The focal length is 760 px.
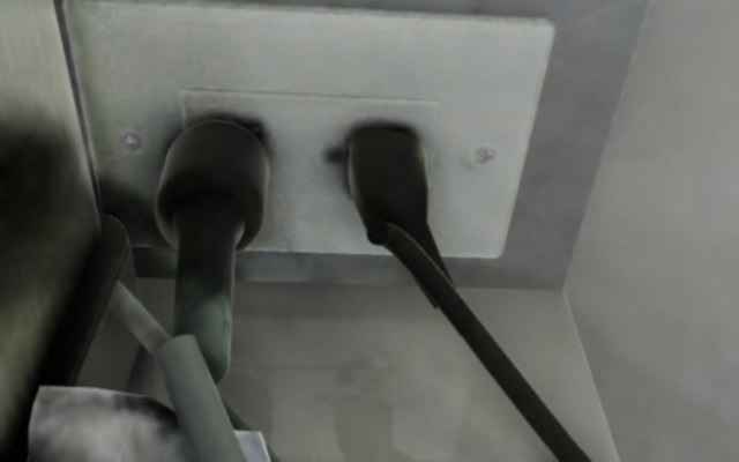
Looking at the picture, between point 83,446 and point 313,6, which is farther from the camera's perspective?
point 313,6

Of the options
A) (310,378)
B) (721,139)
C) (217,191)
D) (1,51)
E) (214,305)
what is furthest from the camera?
(721,139)

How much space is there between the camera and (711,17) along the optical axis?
8.28 inches

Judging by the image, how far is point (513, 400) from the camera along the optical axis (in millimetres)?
176

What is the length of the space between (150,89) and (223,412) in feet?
0.31

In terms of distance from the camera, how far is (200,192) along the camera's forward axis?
18.0cm

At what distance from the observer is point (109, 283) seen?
0.18 m

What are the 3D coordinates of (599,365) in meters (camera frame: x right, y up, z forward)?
(0.091, -0.053, 0.301)

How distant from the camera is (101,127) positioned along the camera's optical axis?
201mm

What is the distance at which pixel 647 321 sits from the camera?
0.29 meters

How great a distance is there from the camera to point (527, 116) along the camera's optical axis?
202 mm

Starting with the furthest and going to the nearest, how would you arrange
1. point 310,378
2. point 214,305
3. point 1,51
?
point 310,378
point 214,305
point 1,51

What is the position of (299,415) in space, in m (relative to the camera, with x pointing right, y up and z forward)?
(-0.019, -0.049, 0.203)

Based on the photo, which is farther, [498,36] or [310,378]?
[310,378]

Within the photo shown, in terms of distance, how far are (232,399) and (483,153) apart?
0.312 ft

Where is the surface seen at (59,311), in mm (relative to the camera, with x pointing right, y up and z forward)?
(-67, -17, 164)

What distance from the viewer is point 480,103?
0.20m

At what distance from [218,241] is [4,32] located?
2.37 inches

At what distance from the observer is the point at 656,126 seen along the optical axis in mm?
232

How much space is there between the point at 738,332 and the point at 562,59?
0.16 metres

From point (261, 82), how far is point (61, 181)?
5.6 cm

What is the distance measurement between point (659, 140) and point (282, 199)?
11.7 centimetres
